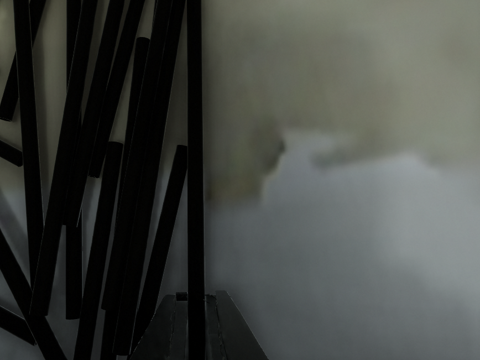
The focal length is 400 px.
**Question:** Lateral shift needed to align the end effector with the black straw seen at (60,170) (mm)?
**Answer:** Left by 34 millimetres.

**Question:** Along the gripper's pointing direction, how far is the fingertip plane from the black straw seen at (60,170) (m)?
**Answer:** 0.021 metres.

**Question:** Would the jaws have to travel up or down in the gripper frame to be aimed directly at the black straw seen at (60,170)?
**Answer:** Up.

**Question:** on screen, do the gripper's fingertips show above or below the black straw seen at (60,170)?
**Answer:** Below.

